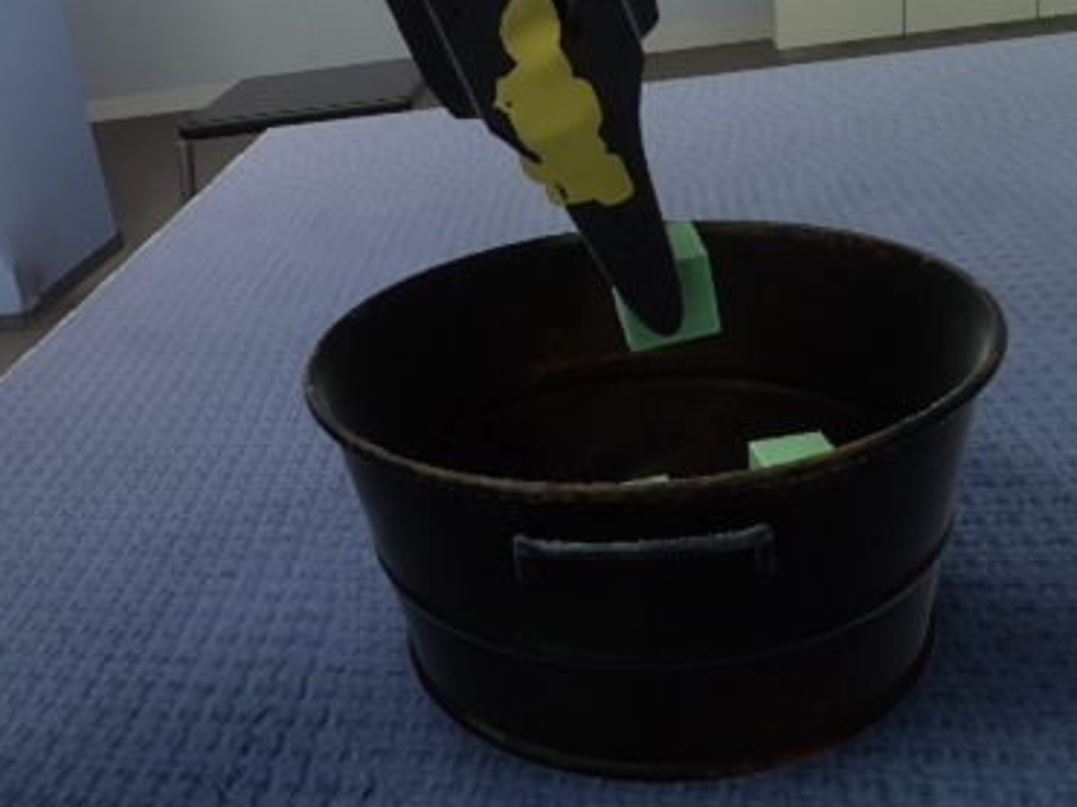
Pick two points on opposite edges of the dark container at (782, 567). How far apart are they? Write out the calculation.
Physical size ≈ 13.7 cm
Edge pixels: (359, 502), (957, 502)
Size in pixels = 957 - 359 = 598 px
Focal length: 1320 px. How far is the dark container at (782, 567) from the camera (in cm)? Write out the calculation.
Distance from the camera = focal length × physical size / size in pixels = 1320 × 13.7 / 598 = 30.2 cm
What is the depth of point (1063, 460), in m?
0.413
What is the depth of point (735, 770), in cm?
30.5
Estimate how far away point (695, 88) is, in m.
0.970
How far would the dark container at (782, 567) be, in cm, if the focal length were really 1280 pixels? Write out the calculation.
Distance from the camera = focal length × physical size / size in pixels = 1280 × 13.7 / 598 = 29.3 cm
